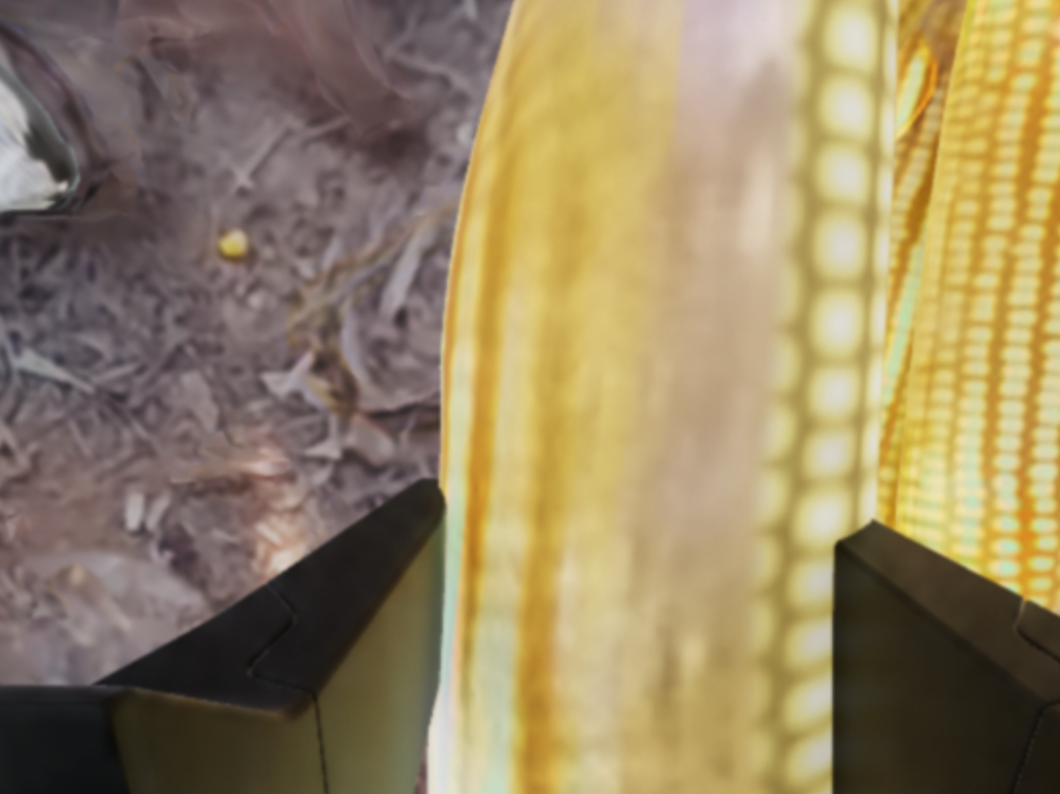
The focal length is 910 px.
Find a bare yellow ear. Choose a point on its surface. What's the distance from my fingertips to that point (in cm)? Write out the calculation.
Where the fingertips would meet: pixel (600, 523), depth ≈ 11.2 cm
Bare yellow ear: pixel (626, 550), depth ≈ 8.4 cm
Forward = object depth - fingertip depth = 8.4 - 11.2 = -2.8 cm
Right of the fingertips ≈ 0.1 cm
Down from the fingertips ≈ 0.1 cm
Total distance = √(forward² + right² + down²) = √((-2.8)² + 0.1² + 0.1²) = 2.8 cm
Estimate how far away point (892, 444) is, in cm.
29.8
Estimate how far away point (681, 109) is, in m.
0.081
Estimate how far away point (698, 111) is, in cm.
8.1
